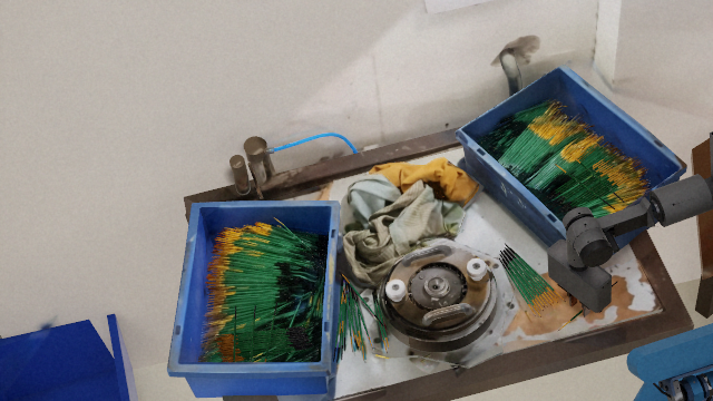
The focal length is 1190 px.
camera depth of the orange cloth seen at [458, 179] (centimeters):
261
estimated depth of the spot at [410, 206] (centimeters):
259
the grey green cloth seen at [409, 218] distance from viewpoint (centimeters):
257
